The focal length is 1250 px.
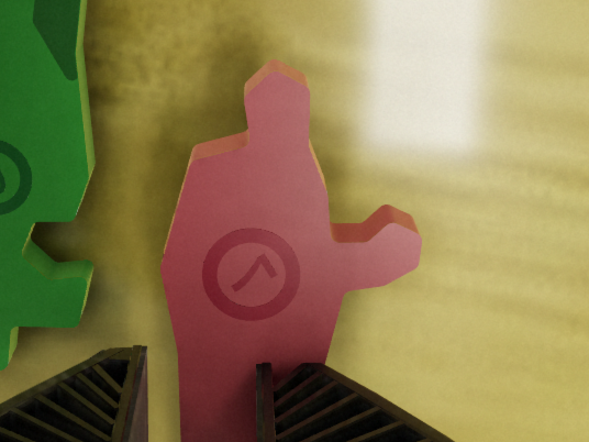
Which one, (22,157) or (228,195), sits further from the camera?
(22,157)

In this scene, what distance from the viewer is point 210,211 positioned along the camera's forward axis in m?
0.14

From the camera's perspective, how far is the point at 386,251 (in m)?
0.14

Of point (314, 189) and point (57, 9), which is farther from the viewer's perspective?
point (57, 9)

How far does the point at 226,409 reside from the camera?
148 millimetres

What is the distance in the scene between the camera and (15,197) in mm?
176

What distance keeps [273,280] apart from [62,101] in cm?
4.7

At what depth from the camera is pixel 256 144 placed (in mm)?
138

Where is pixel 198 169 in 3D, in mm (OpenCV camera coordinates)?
(-11, -6, 139)

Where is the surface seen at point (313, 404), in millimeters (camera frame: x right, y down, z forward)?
(2, 20, 137)

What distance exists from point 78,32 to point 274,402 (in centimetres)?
6.2

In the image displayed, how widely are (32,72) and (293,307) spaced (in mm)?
54

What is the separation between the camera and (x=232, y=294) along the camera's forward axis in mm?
143

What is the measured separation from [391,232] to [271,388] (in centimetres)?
2.2

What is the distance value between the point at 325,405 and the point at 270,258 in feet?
0.06

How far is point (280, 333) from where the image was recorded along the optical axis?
14.5 cm

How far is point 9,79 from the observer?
0.17m

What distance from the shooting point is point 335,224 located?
14.8 cm

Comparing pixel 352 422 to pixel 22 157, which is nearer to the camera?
pixel 352 422

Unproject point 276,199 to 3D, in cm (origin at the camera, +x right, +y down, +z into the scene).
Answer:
(-0.2, -0.2, 14.0)

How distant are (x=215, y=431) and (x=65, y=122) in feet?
0.17
